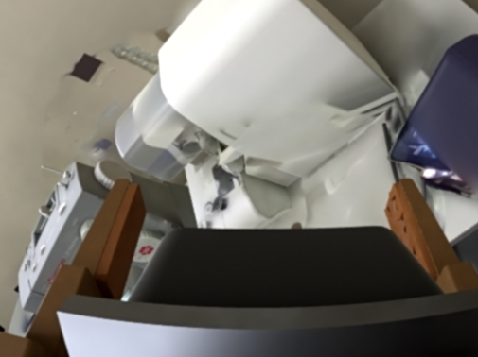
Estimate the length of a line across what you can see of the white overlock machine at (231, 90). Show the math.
Actual size: about 29.8 cm
Endpoints: (171, 35), (315, 167)
Apparent size = sqrt((315 - 171)^2 + (167 - 35)^2) = 195 px
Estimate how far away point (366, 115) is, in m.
0.553
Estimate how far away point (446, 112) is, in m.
0.440
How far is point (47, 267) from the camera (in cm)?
60.6
